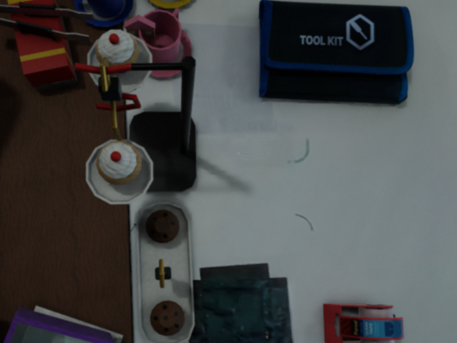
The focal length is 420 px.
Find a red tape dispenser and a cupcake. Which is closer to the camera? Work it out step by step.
Red tape dispenser: pixel (372, 325), depth ~ 57.3 cm
Cupcake: pixel (127, 164), depth ~ 44.5 cm
Compare the depths: 44.5 < 57.3
Closer to the camera: cupcake
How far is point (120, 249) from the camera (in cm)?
63.0
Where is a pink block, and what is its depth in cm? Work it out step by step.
Location: (135, 23)
Edge pixels: (127, 20), (154, 34)
Apparent size = sqrt((154 - 127)**2 + (34 - 20)**2) = 30 px
Real size ~ 4.3 cm
Distance from the camera = focal length * real size / apparent size = 420 * 4.3 / 30 = 60.2 cm
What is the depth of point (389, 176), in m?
0.672
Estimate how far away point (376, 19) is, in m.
0.652
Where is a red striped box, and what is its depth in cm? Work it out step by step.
Location: (45, 61)
Edge pixels: (20, 58), (68, 48)
Apparent size = sqrt((68 - 20)**2 + (58 - 48)**2) = 49 px
Real size ~ 7.1 cm
Distance from the camera = focal length * real size / apparent size = 420 * 7.1 / 49 = 60.9 cm
